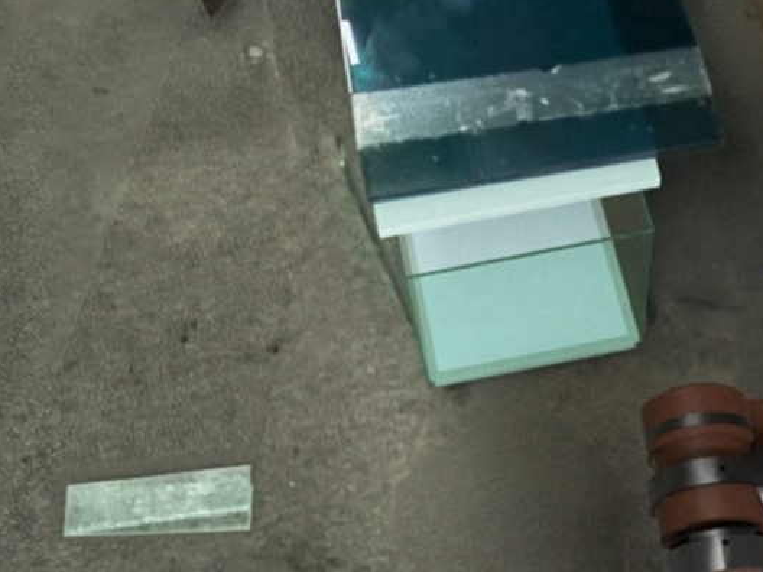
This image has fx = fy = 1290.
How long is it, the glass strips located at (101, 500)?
~146 mm
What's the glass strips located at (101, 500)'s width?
~45 mm
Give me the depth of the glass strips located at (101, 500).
~996 mm
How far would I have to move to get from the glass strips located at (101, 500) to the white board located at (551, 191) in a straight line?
~427 mm
